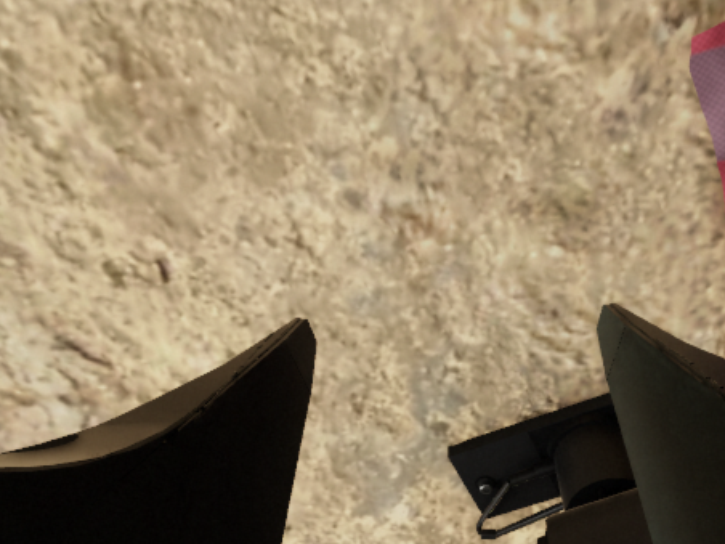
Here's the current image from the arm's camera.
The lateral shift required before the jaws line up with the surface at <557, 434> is 8 centimeters to the right.
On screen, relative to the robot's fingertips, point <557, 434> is lower.
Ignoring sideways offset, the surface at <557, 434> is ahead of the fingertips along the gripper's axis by 10 centimeters.
